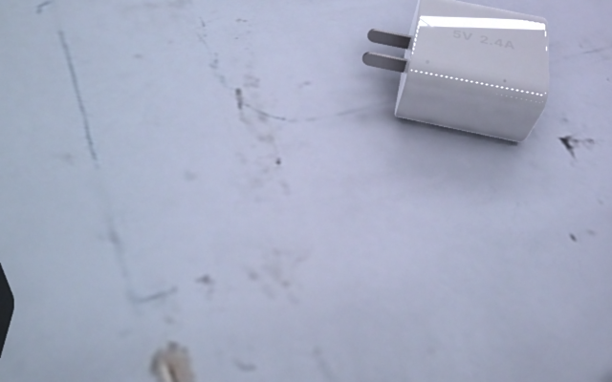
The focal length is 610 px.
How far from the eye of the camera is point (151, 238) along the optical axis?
0.645 feet

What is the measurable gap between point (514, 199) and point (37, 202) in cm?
16.4

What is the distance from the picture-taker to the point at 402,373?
6.98 inches

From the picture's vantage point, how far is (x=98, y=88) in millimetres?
231

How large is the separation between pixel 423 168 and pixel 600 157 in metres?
0.07

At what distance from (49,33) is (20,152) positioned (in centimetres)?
6.1

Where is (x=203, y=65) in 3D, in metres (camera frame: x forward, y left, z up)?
(0.242, 0.041, 0.050)

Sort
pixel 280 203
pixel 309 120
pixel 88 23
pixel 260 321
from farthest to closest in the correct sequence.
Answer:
pixel 88 23 > pixel 309 120 > pixel 280 203 > pixel 260 321

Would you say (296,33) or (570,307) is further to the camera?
(296,33)

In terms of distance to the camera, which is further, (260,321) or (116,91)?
(116,91)

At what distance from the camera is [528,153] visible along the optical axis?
22.9 cm

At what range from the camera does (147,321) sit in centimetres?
18.1

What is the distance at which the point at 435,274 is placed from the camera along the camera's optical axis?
0.20 metres

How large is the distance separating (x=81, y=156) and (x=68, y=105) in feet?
0.08

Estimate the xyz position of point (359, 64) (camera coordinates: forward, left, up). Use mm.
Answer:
(249, -22, 52)

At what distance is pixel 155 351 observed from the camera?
176 millimetres

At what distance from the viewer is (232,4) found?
0.27 metres
